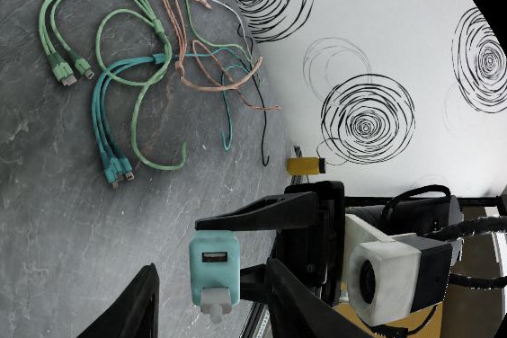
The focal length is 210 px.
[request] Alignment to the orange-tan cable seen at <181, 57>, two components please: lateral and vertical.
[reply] left by 3 cm, then up by 11 cm
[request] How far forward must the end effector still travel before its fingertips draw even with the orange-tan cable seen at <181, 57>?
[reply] 22 cm
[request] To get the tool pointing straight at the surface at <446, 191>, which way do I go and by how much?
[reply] right by 18 cm, then up by 3 cm
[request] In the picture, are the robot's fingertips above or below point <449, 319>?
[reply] above
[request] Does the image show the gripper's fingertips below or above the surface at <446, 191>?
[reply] below
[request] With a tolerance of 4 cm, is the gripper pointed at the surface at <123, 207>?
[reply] no
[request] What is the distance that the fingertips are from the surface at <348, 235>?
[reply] 10 cm
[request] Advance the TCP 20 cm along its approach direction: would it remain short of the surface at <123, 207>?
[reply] no
